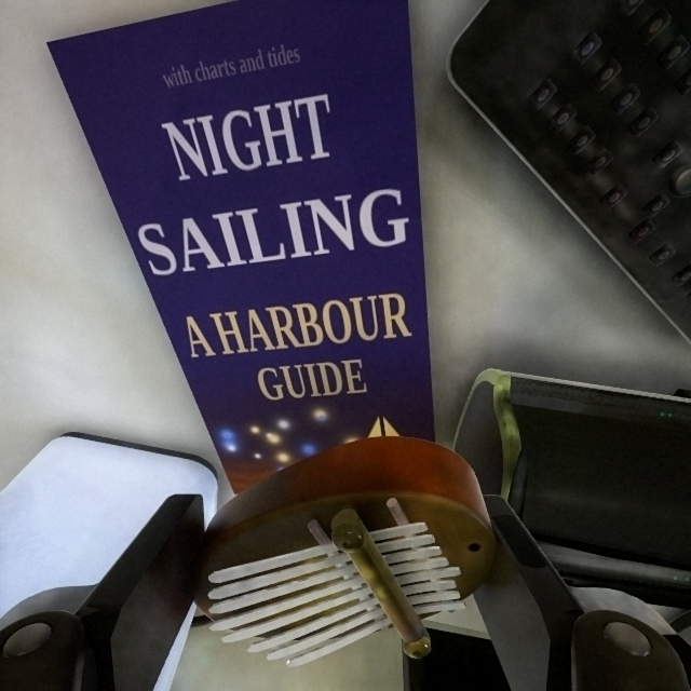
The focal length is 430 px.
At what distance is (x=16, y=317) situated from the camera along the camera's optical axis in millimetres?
202

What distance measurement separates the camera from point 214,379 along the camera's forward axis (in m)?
0.182

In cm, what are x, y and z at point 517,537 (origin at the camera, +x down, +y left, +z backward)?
(3.6, -3.2, -8.1)

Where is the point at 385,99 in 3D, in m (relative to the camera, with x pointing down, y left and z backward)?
(-0.071, -0.012, -0.124)

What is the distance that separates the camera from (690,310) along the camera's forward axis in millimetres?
152

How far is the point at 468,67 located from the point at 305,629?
147 millimetres

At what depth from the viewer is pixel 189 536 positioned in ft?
0.300

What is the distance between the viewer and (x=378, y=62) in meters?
0.119

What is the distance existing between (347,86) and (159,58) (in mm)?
54

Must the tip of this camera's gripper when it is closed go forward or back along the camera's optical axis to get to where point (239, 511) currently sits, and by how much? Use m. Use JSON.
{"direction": "back", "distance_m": 0.017}

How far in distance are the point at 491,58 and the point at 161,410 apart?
0.208 metres

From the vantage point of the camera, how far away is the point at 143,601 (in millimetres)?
70

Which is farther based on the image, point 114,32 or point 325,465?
point 114,32

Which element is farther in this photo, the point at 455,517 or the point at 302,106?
the point at 302,106

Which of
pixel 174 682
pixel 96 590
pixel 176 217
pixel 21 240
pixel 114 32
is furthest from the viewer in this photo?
pixel 174 682

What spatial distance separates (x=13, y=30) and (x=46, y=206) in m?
0.058

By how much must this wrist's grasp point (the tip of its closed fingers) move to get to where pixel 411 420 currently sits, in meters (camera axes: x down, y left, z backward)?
(-0.010, -0.031, -0.080)

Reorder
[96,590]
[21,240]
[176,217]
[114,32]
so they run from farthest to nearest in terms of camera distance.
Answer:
[21,240]
[176,217]
[114,32]
[96,590]

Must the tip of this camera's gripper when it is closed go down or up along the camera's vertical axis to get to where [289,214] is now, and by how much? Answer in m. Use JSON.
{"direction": "up", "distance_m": 0.086}

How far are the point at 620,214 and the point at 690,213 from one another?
21mm

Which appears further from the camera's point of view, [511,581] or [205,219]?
[205,219]

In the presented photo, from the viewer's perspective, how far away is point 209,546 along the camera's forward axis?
0.087 meters

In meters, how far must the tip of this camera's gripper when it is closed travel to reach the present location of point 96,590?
0.054

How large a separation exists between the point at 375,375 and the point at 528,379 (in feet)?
0.192

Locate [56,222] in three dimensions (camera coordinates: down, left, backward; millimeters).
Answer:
(-50, 118, -176)

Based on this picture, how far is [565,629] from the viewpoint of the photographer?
61 millimetres

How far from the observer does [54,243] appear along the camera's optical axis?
181mm
